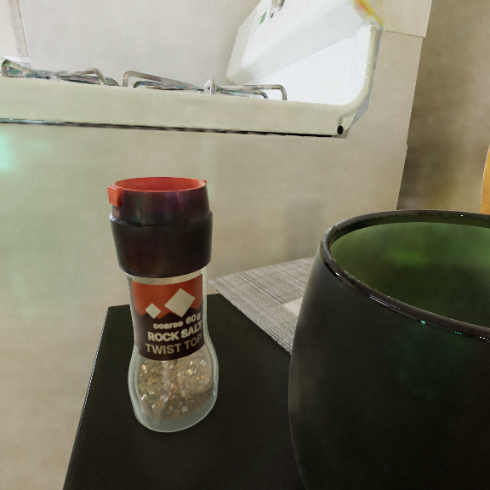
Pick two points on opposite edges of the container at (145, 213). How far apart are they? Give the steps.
Real size: about 12.1 cm
Opposite edges: (158, 177), (177, 431)
Apparent size = sqrt((177 - 158)^2 + (431 - 177)^2) = 255 px
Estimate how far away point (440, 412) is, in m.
0.062
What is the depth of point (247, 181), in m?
0.391
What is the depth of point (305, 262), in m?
0.369
